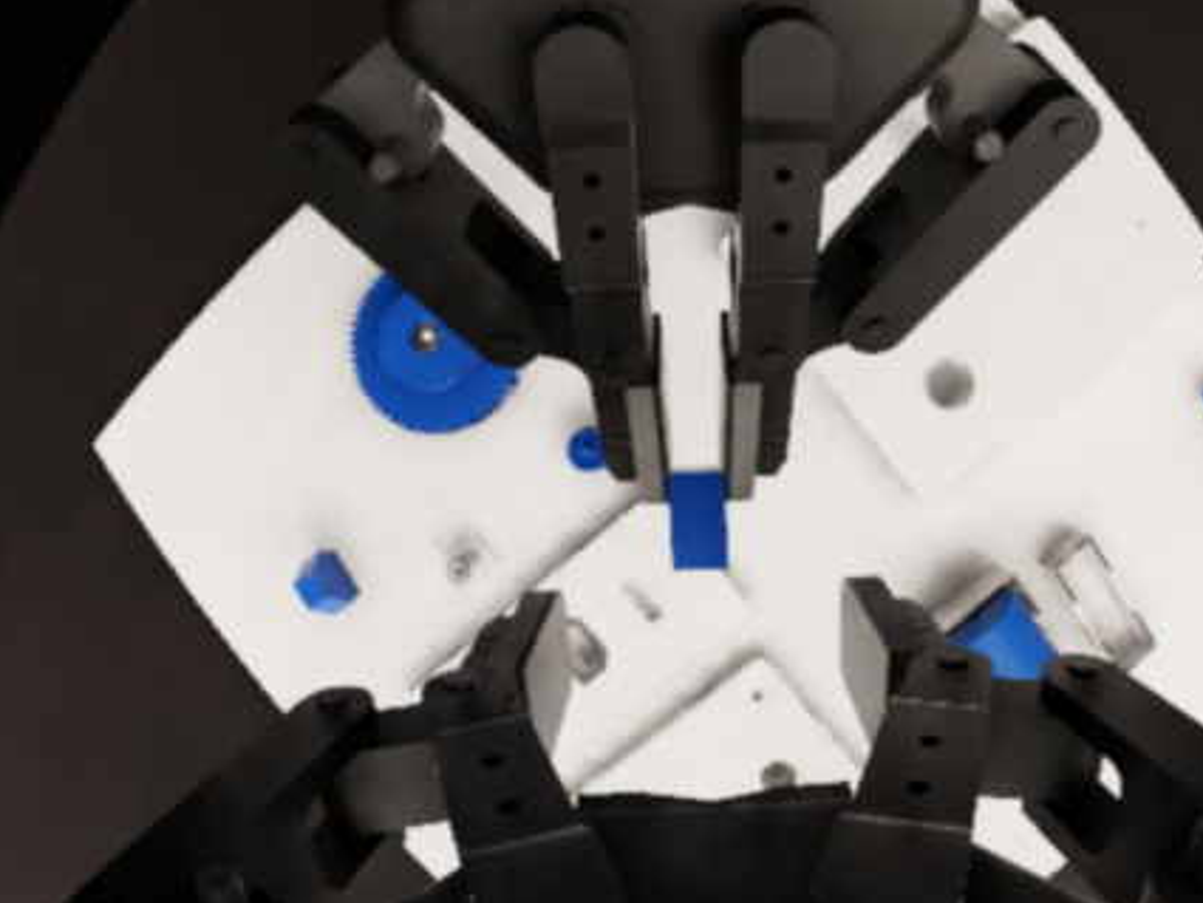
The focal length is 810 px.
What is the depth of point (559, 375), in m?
0.262
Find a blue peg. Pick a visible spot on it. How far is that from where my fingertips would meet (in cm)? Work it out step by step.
Where the fingertips would meet: at (704, 637), depth ≈ 15.3 cm
Blue peg: at (692, 493), depth ≈ 16.9 cm
Ahead = object depth − fingertip depth = 16.9 − 15.3 = 1.6 cm
Right of the fingertips ≈ -0.3 cm
Down from the fingertips ≈ -2.8 cm
Total distance = √(ahead² + right² + down²) = √(1.6² + (-0.3)² + (-2.8)²) = 3.2 cm
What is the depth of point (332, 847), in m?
0.100
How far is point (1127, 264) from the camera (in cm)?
24.9
